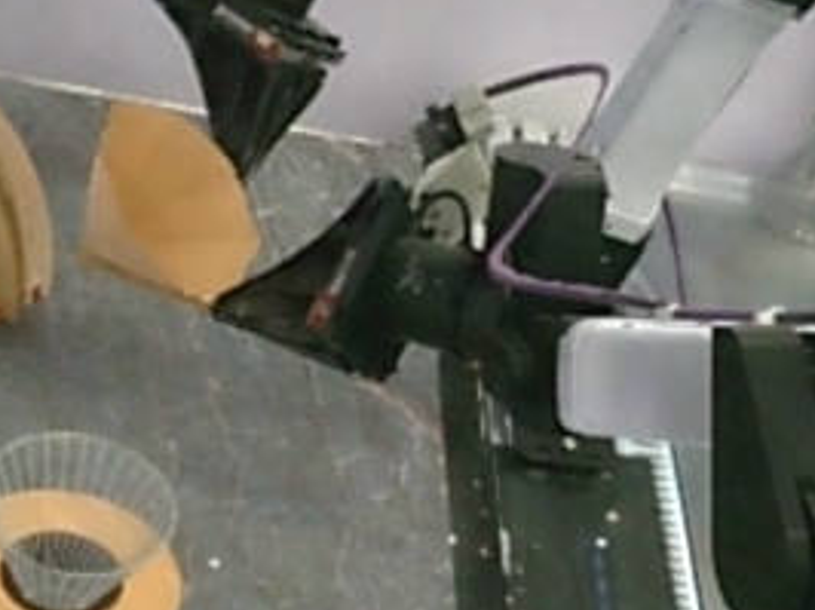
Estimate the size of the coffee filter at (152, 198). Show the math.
Actual size ≈ 10.2 cm
Opposite edges: (91, 176), (260, 238)
Apparent size = sqrt((260 - 91)^2 + (238 - 176)^2) = 180 px
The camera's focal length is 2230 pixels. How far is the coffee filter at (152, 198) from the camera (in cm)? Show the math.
Distance from the camera = focal length * actual size / apparent size = 2230 * 10.2 / 180 = 126.4 cm
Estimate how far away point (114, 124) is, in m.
1.260
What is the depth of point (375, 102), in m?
1.767
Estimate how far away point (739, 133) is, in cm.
181.3
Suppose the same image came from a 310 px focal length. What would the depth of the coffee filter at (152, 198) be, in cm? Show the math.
Distance from the camera = focal length * actual size / apparent size = 310 * 10.2 / 180 = 17.6 cm
